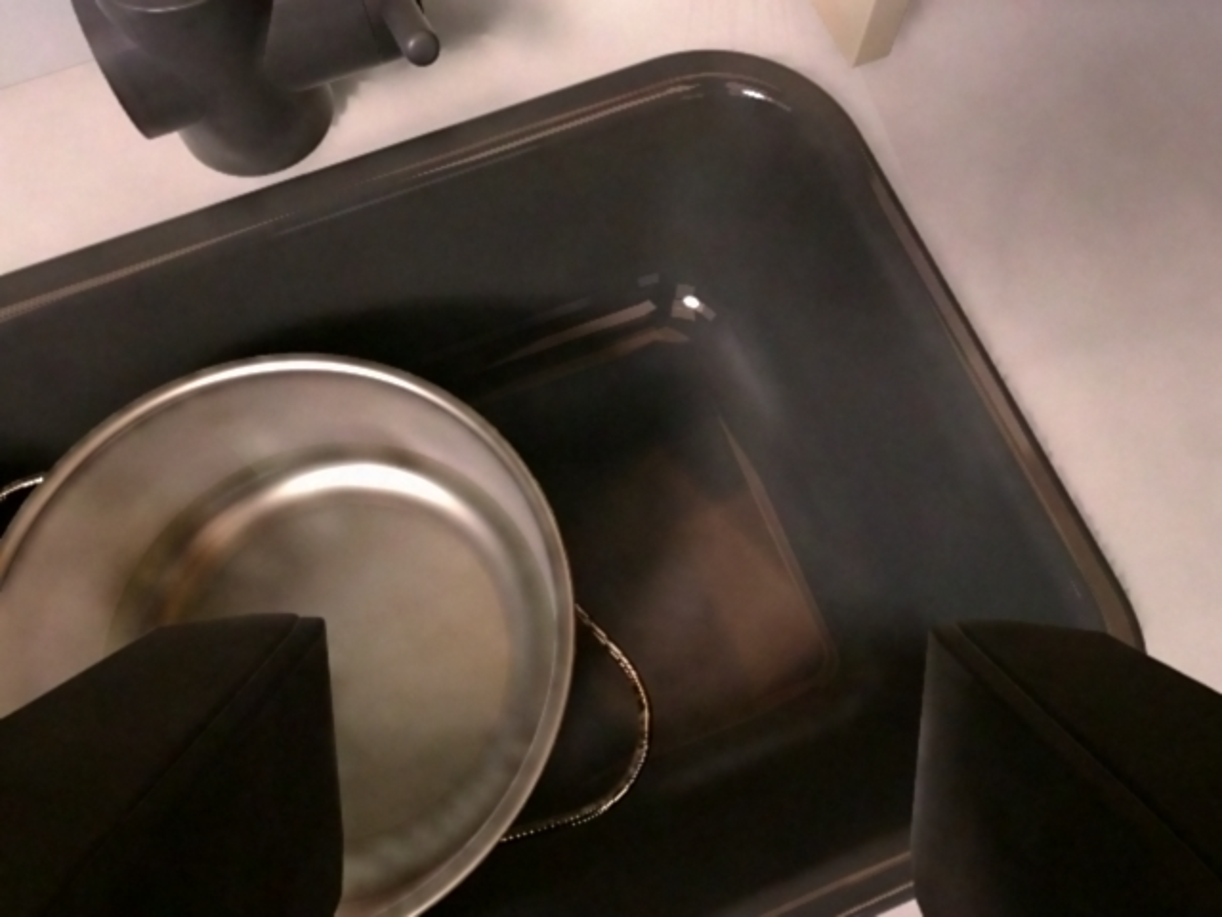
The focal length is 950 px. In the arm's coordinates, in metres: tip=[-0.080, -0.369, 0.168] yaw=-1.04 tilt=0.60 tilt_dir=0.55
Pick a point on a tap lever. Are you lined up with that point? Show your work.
Tap lever: pixel (390, 25)
Where the gripper would land if lowered straight down: (623, 759)
Offset right in the image ≈ -0.045 m
Offset up in the image ≈ 0.132 m
Image right, in the arm's axes = (cos(yaw), sin(yaw)) = (cos(-1.04), sin(-1.04)) = (0.506, -0.862)
Image up, in the arm's axes = (-sin(yaw), cos(yaw)) = (0.862, 0.506)
Move = offset right × image right + offset up × image up = -0.045 × (0.506, -0.862) + 0.132 × (0.862, 0.506) = (0.091, 0.106) m
Goal = tip + move = (-0.080, -0.369) + (0.091, 0.106) = (0.011, -0.263) m
Length of the move = √(0.091² + 0.106²) = 0.140 m
Lined up (within 0.02 m)? 0.140 ≥ 0.02, so no
